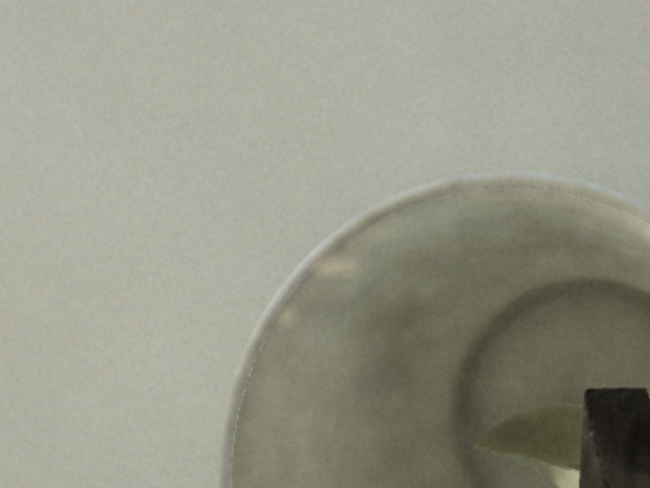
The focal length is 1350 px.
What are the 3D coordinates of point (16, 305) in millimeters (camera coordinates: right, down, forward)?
(-78, 15, 347)

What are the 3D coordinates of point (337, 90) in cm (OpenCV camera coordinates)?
(0.3, -3.7, 32.3)

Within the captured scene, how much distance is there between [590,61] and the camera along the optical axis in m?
0.305

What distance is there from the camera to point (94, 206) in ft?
1.120

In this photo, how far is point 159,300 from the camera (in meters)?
0.335

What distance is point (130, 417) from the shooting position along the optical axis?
0.336 metres

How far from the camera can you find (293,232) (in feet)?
1.067

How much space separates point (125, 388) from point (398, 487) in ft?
0.314

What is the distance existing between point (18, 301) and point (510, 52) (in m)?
0.139

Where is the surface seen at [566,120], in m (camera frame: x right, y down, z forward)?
(0.055, -0.028, 0.306)

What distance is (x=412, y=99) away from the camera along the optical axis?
31.8 cm

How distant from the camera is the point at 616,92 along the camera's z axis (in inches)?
11.93

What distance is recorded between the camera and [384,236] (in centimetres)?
20.9

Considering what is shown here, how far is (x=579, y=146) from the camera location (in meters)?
0.305
